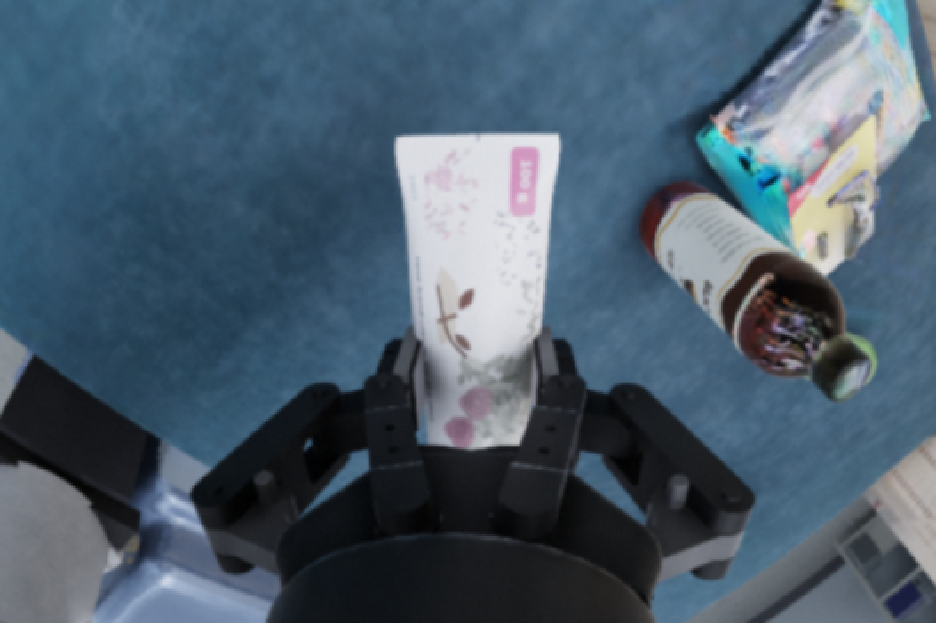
What's the horizontal offset of the yellow razor card pack @ (842,217) from the tool tip in this view? Use centimeters. Digits only. Positive means right.

28.5

How far to the side of the end effector does the dark bottle @ (752,302) lie? Use centimeters. Digits only. Positive means right.

14.1

How far does the hand have to reach forward to get level with the yellow razor card pack @ (842,217)? Use centimeters. Digits only.

21.7

Estimate the distance from the camera to the dark bottle @ (752,302). Use centimeters. Digits only.

28.6

